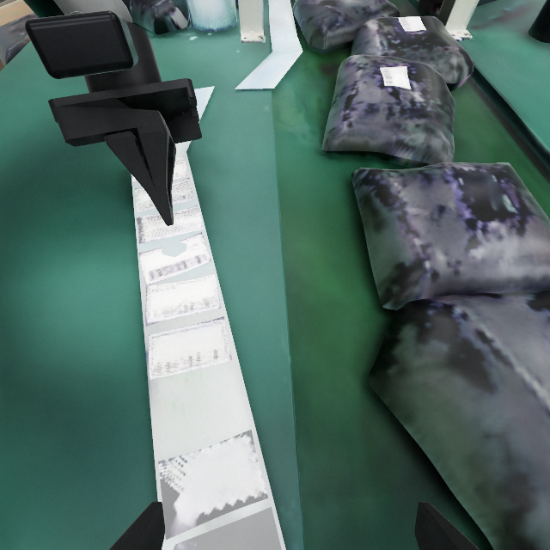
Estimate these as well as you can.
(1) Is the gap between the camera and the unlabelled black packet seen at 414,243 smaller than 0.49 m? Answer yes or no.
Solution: yes
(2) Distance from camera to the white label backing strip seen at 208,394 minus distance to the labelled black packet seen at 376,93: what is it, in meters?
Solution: -0.158 m
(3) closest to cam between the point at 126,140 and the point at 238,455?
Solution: the point at 238,455
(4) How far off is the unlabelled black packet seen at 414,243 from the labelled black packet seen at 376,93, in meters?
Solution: 0.225 m
